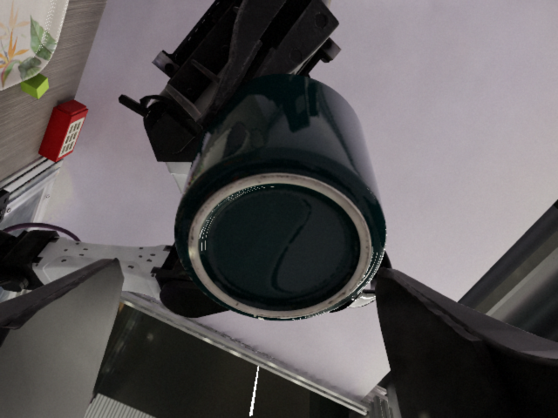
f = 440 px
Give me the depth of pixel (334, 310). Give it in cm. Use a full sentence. Pixel (334, 310) has a depth from the camera of 18.5 centimetres.
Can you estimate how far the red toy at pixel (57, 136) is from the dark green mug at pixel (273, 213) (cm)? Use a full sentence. The distance from the dark green mug at pixel (273, 213) to the red toy at pixel (57, 136) is 72.9 centimetres.
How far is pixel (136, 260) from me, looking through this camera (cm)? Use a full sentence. By my estimate, pixel (136, 260) is 58.0 centimetres from the camera.
